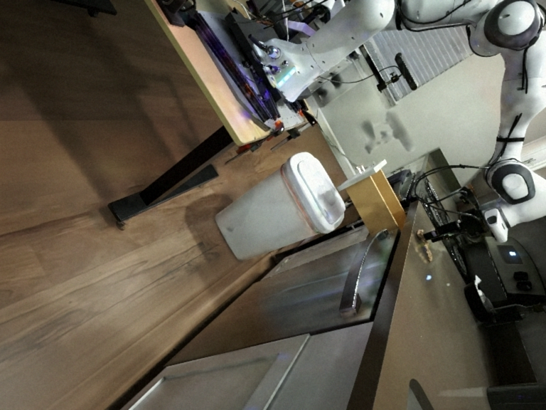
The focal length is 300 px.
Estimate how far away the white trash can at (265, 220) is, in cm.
156.4
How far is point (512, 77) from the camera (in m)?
0.770
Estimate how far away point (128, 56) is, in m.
1.663
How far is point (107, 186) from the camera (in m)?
1.245
